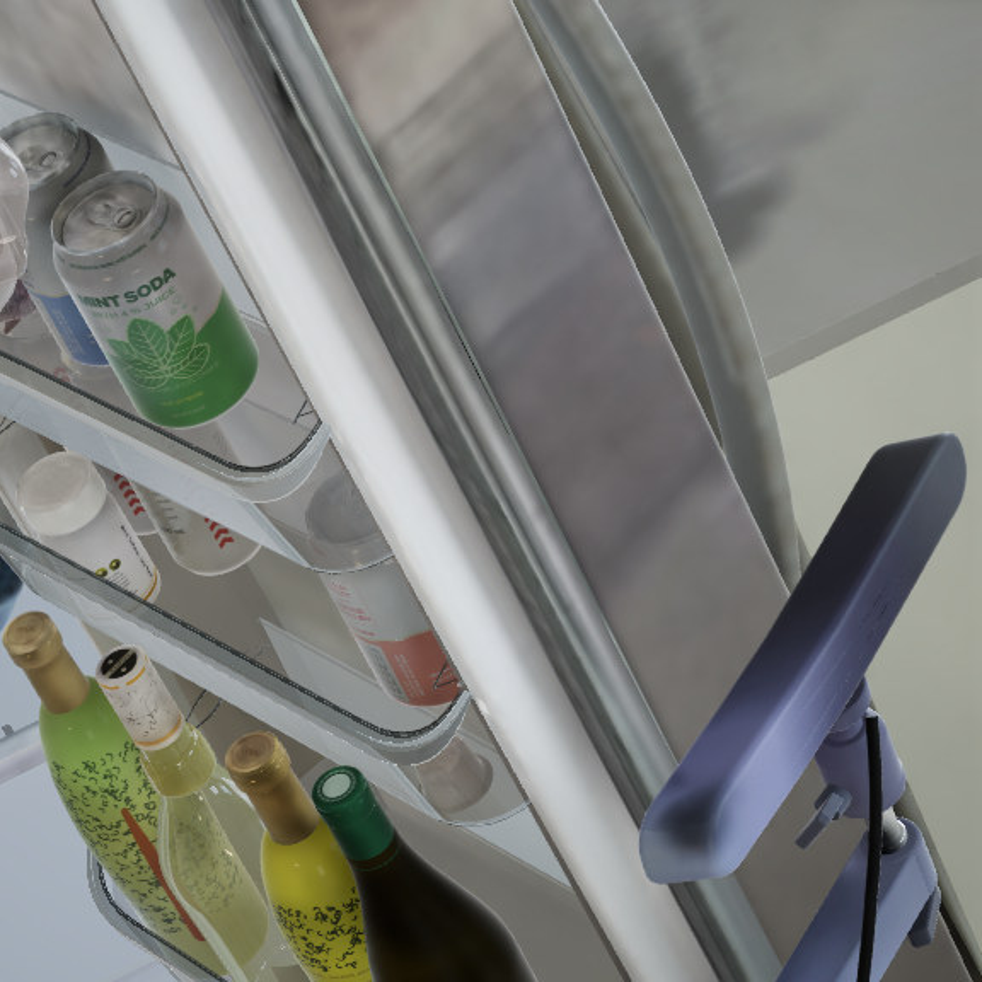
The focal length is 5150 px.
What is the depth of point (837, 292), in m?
2.984
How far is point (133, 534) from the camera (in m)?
2.648
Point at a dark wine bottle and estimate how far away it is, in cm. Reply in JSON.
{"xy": [411, 912], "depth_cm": 252.5}
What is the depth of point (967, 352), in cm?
300.9
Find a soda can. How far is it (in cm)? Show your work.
Position in the image: (205, 345)
Opposite edges: (87, 182), (221, 417)
Size in the image = √((221 - 87)² + (417 - 182)²) = 271 px
Actual size ≈ 12.9 cm
Depth = focal length × actual size / size in the image = 5150 × 12.9 / 271 = 245.1 cm
